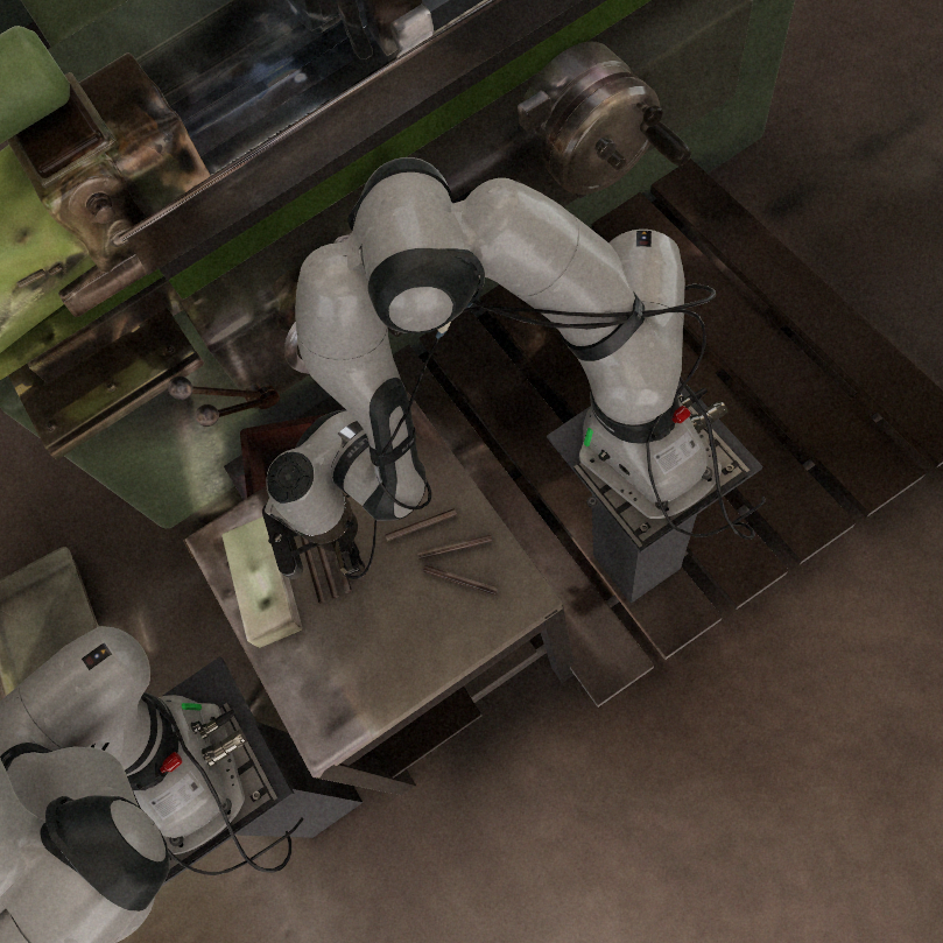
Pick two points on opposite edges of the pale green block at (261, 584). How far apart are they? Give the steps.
Physical span ~ 19.8 cm
Edges: (245, 524), (276, 640)
Span in pixels = sqrt((276 - 245)**2 + (640 - 524)**2) = 120 px
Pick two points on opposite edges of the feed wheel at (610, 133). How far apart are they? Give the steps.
Physical span ~ 19.8 cm
Edges: (551, 152), (662, 118)
Span in pixels = sqrt((662 - 551)**2 + (152 - 118)**2) = 116 px
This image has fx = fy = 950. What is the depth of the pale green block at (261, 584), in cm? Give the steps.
Depth = focal length * physical span / span in pixels = 950 * 19.8 / 120 = 156.8 cm
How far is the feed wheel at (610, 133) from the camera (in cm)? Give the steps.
Depth = focal length * physical span / span in pixels = 950 * 19.8 / 116 = 162.2 cm
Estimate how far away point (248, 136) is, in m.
1.632
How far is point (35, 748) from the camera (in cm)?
104.2
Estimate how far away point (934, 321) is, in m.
2.308
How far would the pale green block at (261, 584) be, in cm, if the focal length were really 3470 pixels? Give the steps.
Depth = focal length * physical span / span in pixels = 3470 * 19.8 / 120 = 572.5 cm
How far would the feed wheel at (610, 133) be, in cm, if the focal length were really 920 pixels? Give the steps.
Depth = focal length * physical span / span in pixels = 920 * 19.8 / 116 = 157.0 cm
